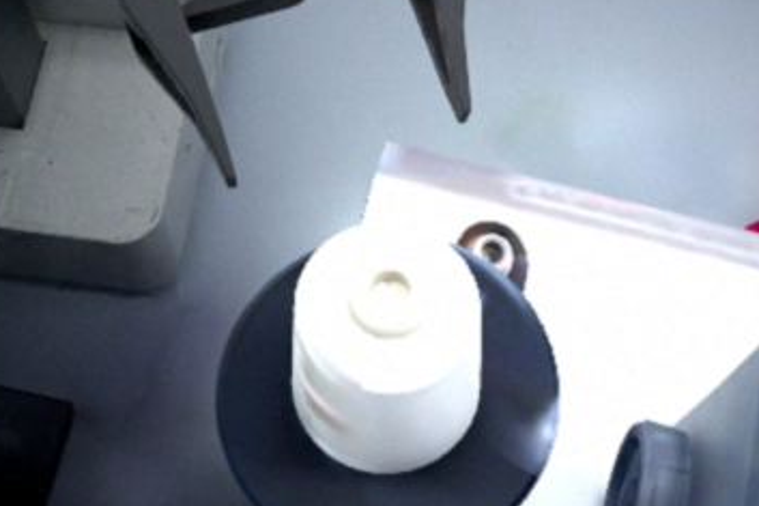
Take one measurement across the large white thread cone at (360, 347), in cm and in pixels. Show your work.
Physical size ≈ 6.4 cm
Edge pixels: (292, 347), (481, 347)
Apparent size = 481 − 292 = 189 px
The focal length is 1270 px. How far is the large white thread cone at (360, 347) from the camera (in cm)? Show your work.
Distance from the camera = focal length × physical size ÷ apparent size = 1270 × 6.4 ÷ 189 = 43.0 cm
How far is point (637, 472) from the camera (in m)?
0.741
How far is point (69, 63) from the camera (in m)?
1.573
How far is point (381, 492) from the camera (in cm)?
49.3
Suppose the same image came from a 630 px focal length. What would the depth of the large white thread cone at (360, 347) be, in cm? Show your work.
Distance from the camera = focal length × physical size ÷ apparent size = 630 × 6.4 ÷ 189 = 21.3 cm
